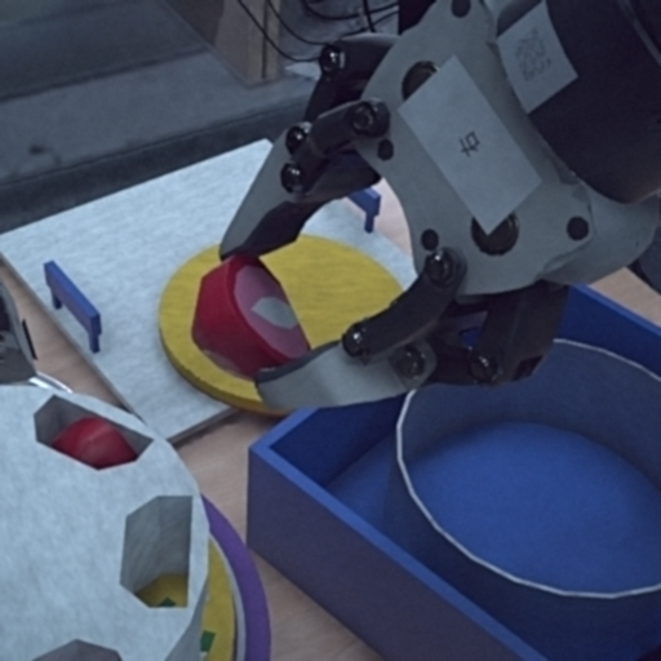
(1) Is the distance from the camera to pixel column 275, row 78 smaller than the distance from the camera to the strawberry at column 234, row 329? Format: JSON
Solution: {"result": false}
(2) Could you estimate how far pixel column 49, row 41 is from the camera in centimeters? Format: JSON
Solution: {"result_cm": 201.4}
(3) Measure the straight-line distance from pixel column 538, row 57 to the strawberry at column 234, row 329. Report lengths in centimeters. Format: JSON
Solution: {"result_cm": 11.5}
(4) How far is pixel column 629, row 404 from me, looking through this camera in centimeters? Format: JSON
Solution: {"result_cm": 54.8}
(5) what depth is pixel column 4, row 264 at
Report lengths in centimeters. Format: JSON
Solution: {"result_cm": 65.5}
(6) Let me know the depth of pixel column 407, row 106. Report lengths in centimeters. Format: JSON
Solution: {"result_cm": 27.1}
